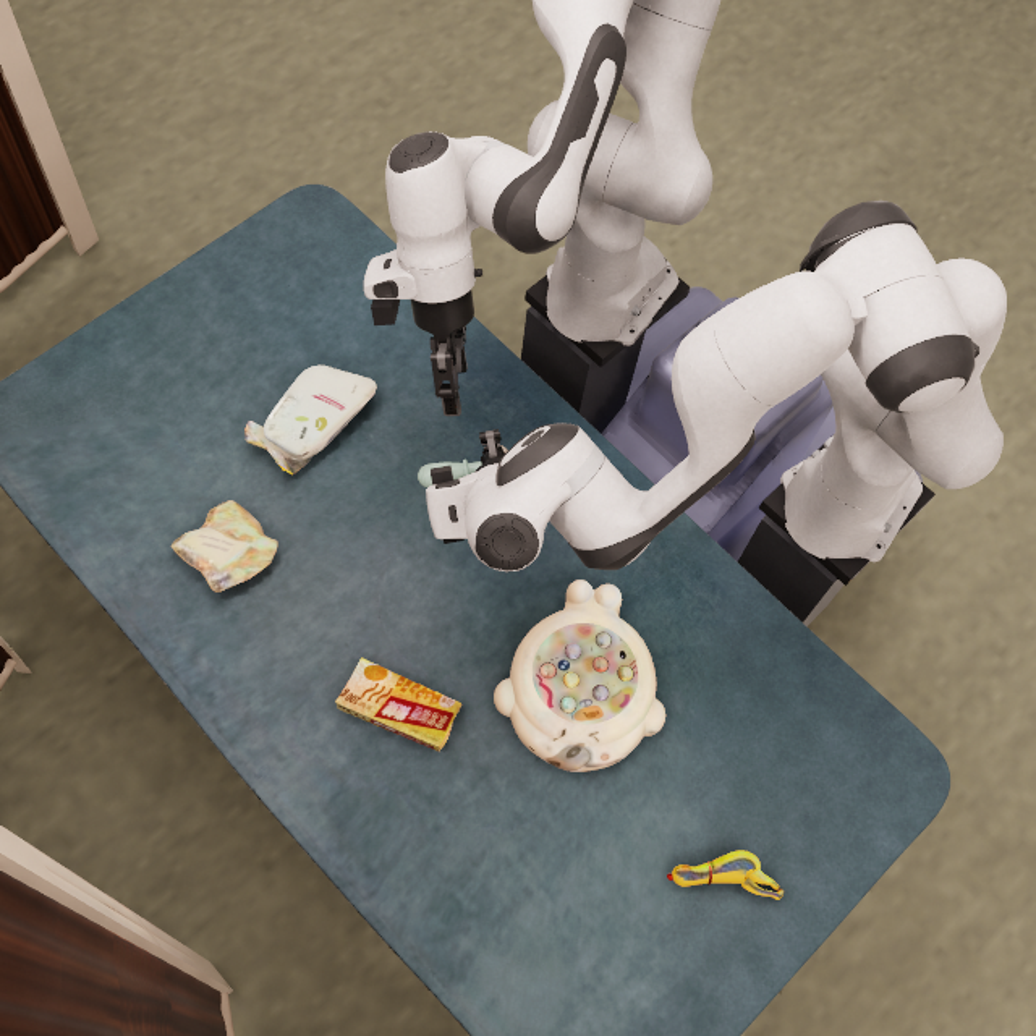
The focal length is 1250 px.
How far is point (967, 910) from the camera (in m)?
2.340
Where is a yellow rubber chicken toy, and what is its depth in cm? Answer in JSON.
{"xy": [713, 873], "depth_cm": 160.3}
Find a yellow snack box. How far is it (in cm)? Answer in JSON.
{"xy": [416, 709], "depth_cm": 166.9}
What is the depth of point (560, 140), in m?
1.367
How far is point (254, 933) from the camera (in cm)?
224.1
